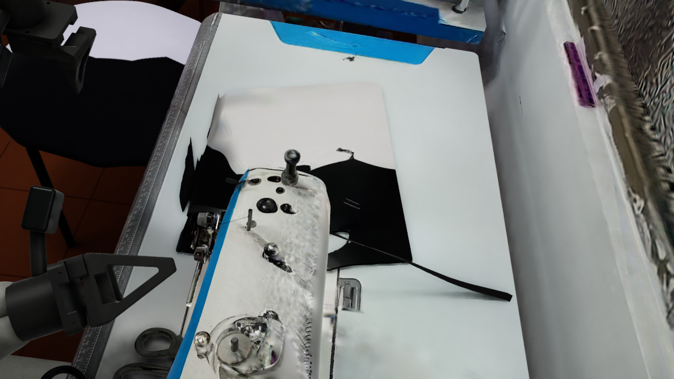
In this picture, how far from the camera is the purple rod at x=583, y=90 in cm? Answer: 83.0 centimetres.
In this picture, how far from the camera is pixel x=139, y=29 in cm? Answer: 122.2 centimetres.
In this picture, how far from the camera is the black strip at x=493, y=293 in cm? Answer: 73.3 centimetres.
In this picture, how far from the camera is the white sewing machine at x=266, y=263 in cm? Answer: 46.7 centimetres.
In this picture, how far from the camera is the large grey scissors at x=170, y=353 in cm? Answer: 61.8 centimetres.
In this picture, how far from the camera is pixel x=121, y=230 in cm? Answer: 161.0 centimetres.
